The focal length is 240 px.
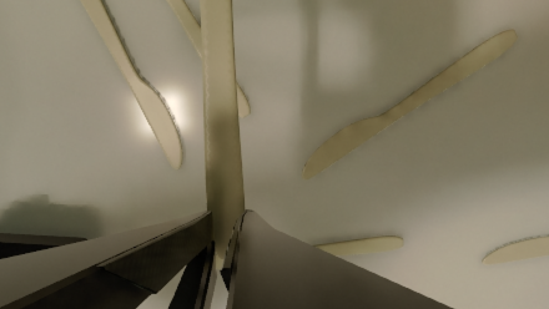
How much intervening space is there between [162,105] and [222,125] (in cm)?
10.4

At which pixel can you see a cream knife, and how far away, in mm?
[504, 42], 155 mm

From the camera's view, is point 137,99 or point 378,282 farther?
point 137,99

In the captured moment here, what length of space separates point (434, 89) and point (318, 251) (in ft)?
0.55

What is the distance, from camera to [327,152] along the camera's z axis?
0.17 meters

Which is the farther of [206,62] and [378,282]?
[206,62]

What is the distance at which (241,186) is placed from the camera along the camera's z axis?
81 mm

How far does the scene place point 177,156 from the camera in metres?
0.17

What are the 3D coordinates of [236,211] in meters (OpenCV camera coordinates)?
(-0.014, 0.020, 0.082)

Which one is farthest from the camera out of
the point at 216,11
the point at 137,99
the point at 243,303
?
the point at 137,99

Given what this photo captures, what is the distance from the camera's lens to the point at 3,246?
16.2 centimetres

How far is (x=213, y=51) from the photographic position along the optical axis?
0.07 metres

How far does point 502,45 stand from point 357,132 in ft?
0.33

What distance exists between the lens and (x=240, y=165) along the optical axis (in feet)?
0.26

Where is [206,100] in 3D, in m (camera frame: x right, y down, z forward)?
(-0.022, -0.017, 0.072)

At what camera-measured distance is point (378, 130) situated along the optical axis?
0.17 meters

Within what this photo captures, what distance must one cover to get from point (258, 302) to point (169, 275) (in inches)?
1.27

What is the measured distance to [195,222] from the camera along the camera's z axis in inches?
2.34
